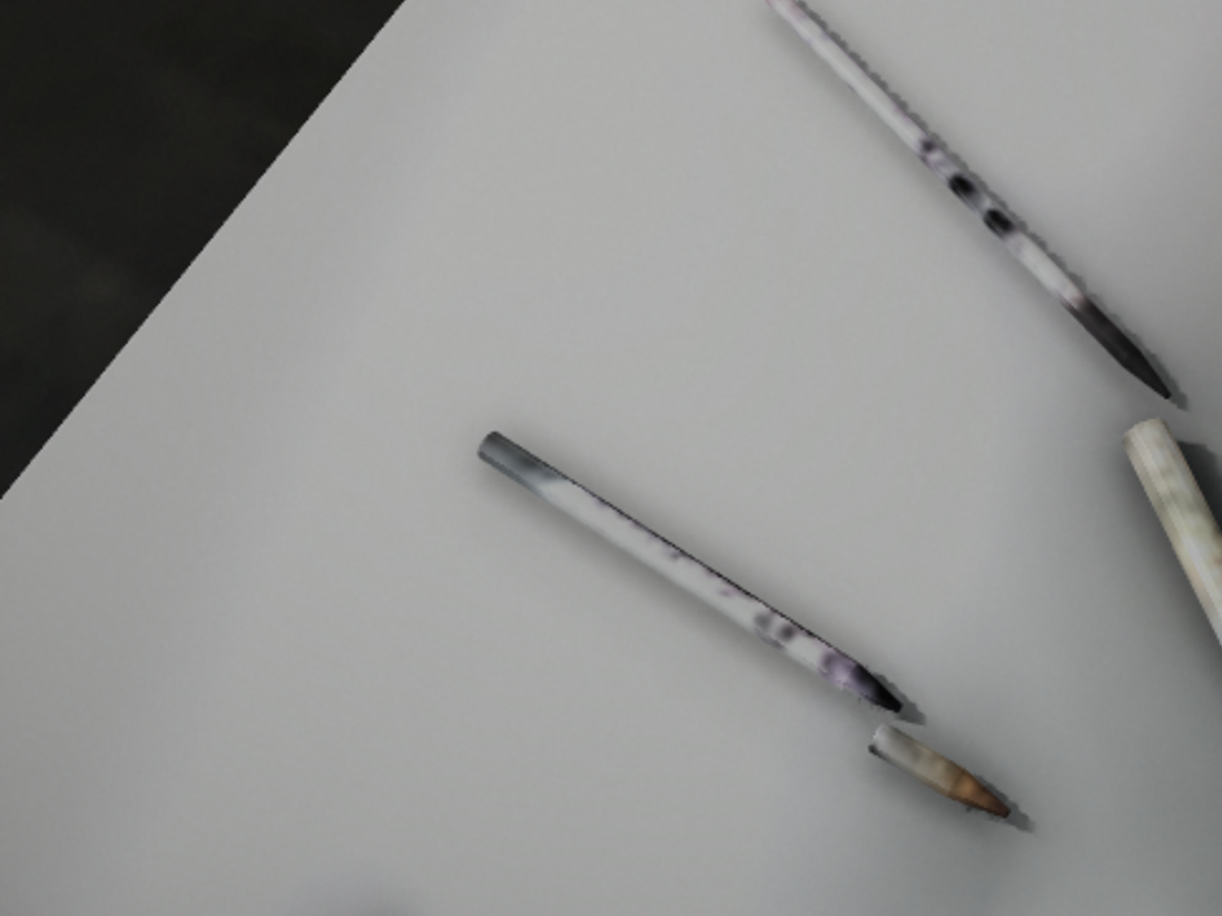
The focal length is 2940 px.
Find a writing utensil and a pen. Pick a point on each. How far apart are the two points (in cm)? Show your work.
Writing utensil: pixel (897, 754), depth ≈ 67.9 cm
Pen: pixel (663, 563), depth ≈ 70.3 cm
Difference across the image ≈ 6.9 cm
Depth difference = 70.3 − 67.9 = 2.4 cm
Straight-line distance = √(difference across the image² + depth difference²) = √(6.9² + 2.4²) = 7.3 cm
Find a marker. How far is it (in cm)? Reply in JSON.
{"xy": [1155, 440], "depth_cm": 70.7}
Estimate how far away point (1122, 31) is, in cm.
77.3
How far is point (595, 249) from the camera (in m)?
0.751
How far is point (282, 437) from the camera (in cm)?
73.1
